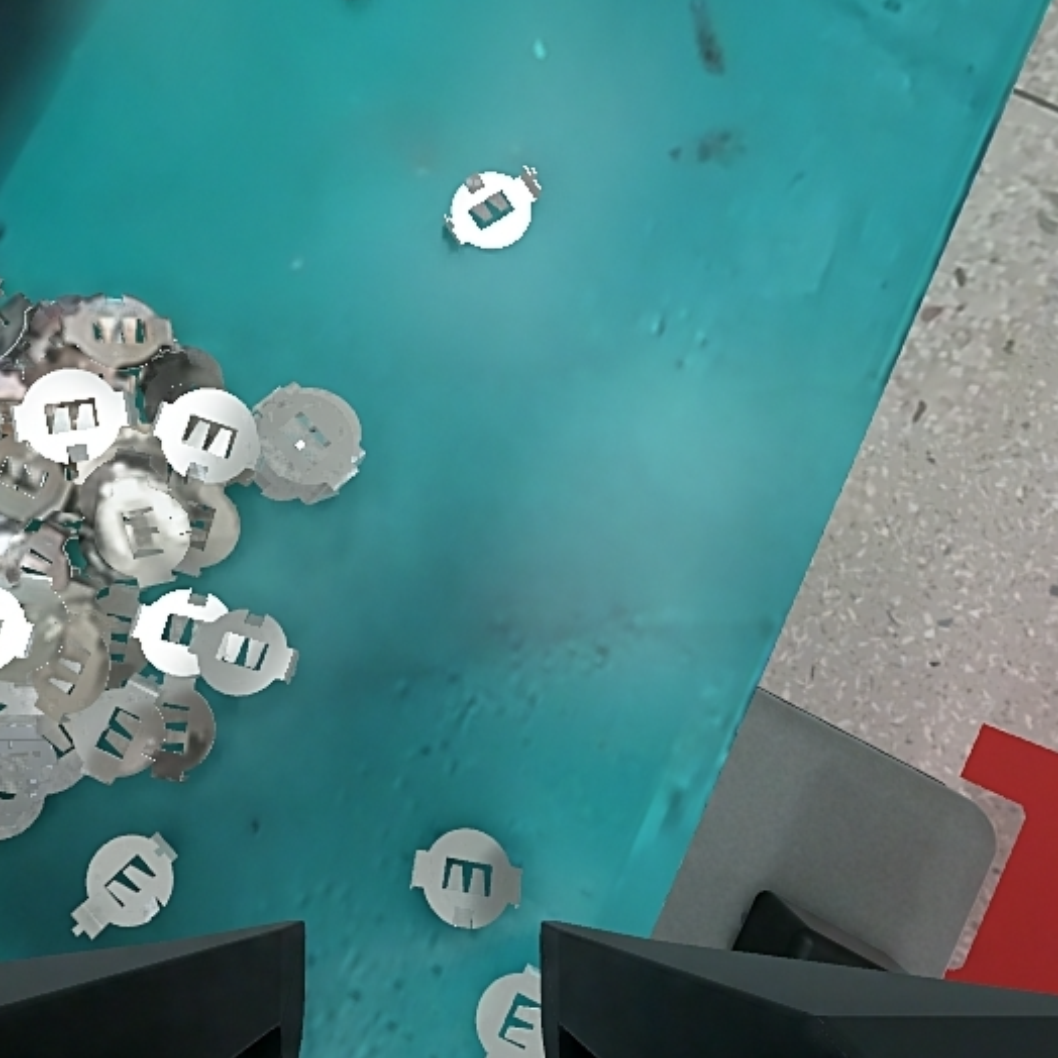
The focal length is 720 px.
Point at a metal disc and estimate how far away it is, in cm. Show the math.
Position in the image: (465, 842)
Opposite edges: (432, 844), (500, 912)
Size in the image = √((500 - 432)² + (912 - 844)²) = 96 px
Real size ≈ 1.8 cm
Distance from the camera = focal length · real size / size in the image = 720 · 1.8 / 96 = 13.5 cm
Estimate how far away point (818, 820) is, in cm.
65.5
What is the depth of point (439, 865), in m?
0.143
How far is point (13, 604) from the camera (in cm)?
14.1
